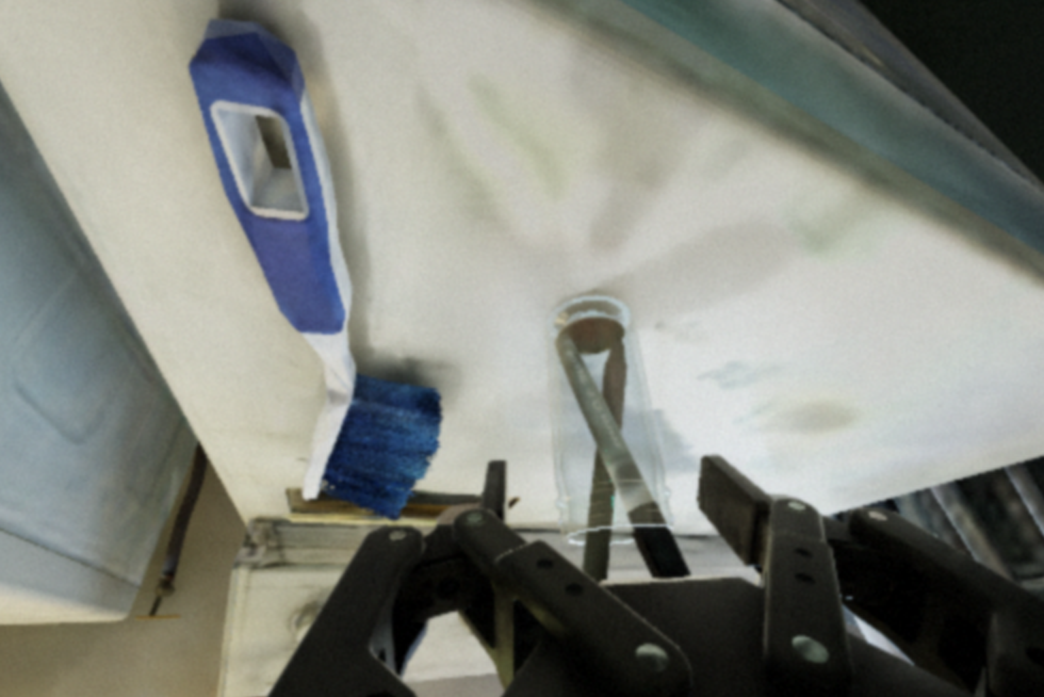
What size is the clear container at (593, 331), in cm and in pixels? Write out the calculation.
Physical size ≈ 10.8 cm
Edge pixels: (575, 298), (621, 543)
Apparent size = √((621 − 575)² + (543 − 298)²) = 249 px
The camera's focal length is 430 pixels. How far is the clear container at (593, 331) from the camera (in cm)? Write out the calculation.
Depth = focal length × physical size ÷ apparent size = 430 × 10.8 ÷ 249 = 18.7 cm
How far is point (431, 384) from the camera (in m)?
0.254
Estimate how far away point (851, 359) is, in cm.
25.9
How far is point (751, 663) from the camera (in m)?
0.071
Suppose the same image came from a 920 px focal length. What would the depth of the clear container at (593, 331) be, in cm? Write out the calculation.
Depth = focal length × physical size ÷ apparent size = 920 × 10.8 ÷ 249 = 39.9 cm
